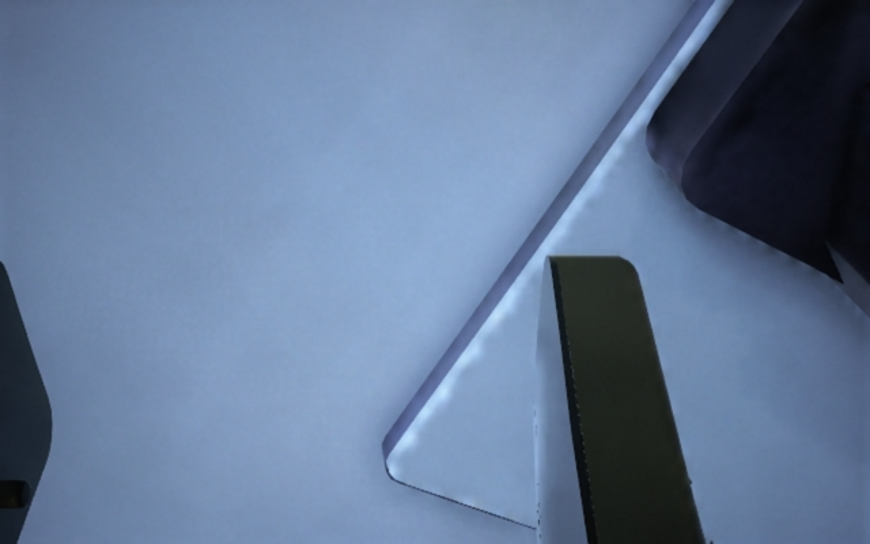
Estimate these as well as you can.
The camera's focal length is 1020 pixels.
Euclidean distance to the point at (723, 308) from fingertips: 4.3 inches
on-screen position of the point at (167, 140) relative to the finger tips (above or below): Above
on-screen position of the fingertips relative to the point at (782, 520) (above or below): Above
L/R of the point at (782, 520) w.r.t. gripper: Right
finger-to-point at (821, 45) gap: 3.5 inches
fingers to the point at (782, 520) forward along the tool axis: 2.6 inches
